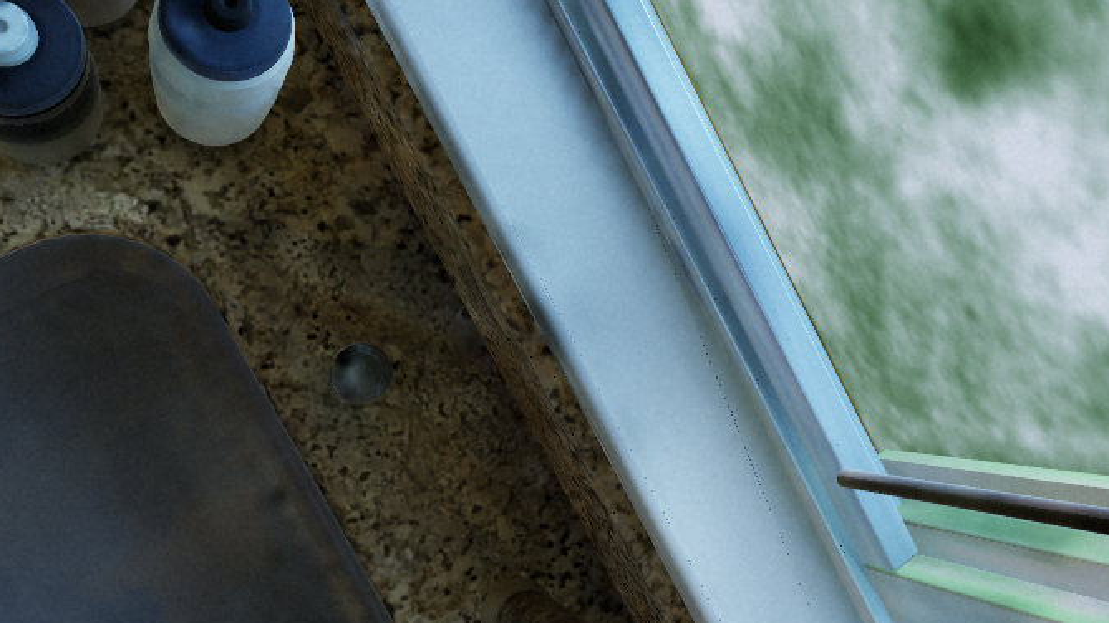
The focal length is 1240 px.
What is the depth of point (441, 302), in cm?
89.1
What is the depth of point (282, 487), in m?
1.061
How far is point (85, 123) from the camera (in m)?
0.724
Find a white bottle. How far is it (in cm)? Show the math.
Pixel: (221, 25)
Edge pixels: (149, 49), (294, 49)
Apparent size = 294 - 149 = 145 px
Real size ≈ 7.6 cm
Distance from the camera = focal length * real size / apparent size = 1240 * 7.6 / 145 = 65.0 cm
